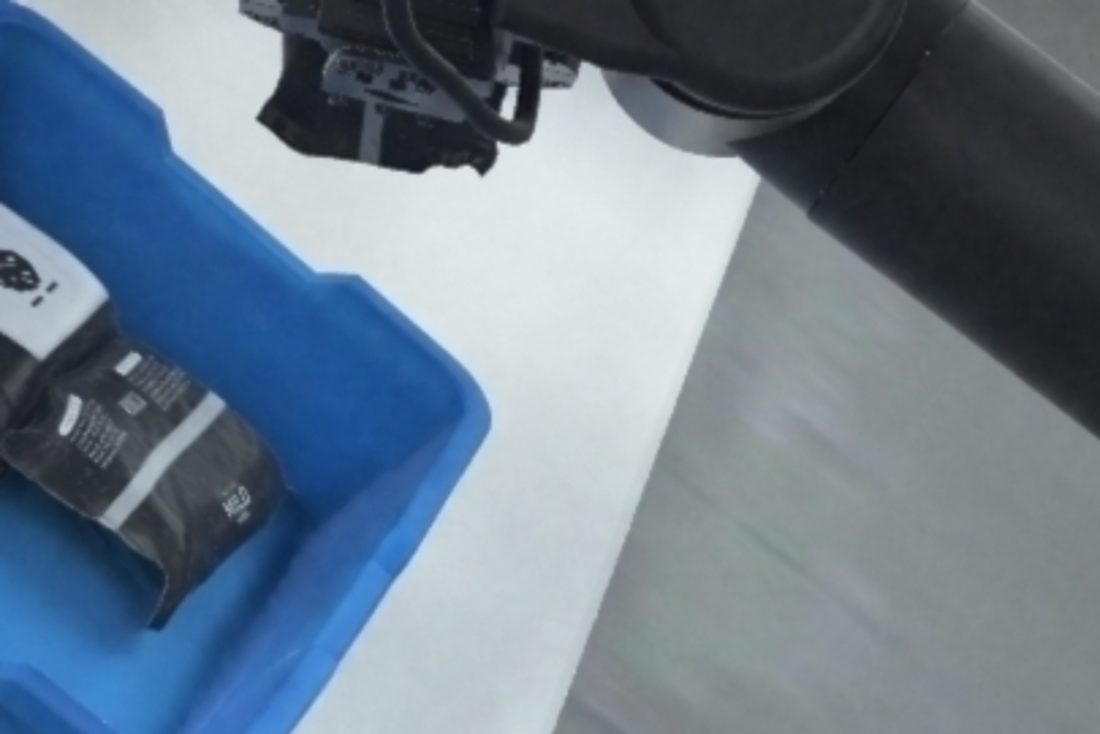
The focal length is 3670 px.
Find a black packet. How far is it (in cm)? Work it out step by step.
Position in the image: (172, 479)
Edge pixels: (50, 380), (228, 558)
Span in the image = sqrt((228 - 50)^2 + (558 - 380)^2) = 252 px
True span: about 8.5 cm
Depth = focal length * true span / span in the image = 3670 * 8.5 / 252 = 123.8 cm
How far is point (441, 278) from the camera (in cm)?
152.1
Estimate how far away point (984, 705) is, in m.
3.25
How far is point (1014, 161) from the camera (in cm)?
96.3
